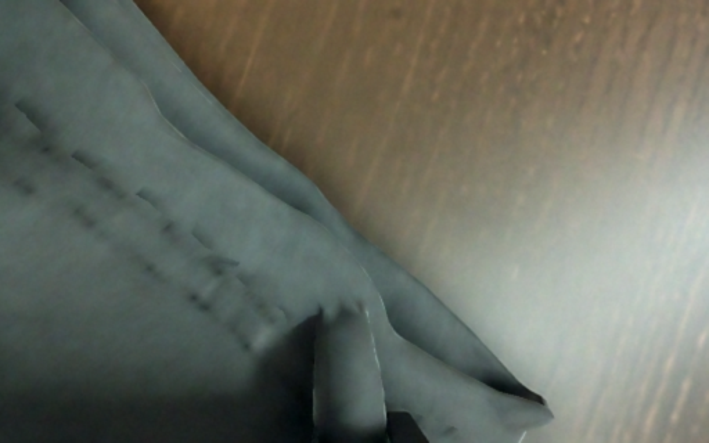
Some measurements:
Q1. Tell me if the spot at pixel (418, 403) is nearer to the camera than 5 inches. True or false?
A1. True.

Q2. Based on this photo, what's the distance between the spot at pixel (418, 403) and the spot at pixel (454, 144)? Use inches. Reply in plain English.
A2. The 3D distance between the spot at pixel (418, 403) and the spot at pixel (454, 144) comes to 2.0 inches.

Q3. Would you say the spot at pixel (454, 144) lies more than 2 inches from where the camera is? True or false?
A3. True.

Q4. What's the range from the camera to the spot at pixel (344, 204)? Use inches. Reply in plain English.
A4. The z-distance from the camera to the spot at pixel (344, 204) is 4.8 inches.

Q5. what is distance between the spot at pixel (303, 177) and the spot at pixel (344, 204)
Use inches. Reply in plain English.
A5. The vector from the spot at pixel (303, 177) to the spot at pixel (344, 204) has a length of 0.4 inches.

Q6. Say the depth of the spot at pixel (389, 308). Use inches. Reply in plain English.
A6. The depth of the spot at pixel (389, 308) is 4.6 inches.

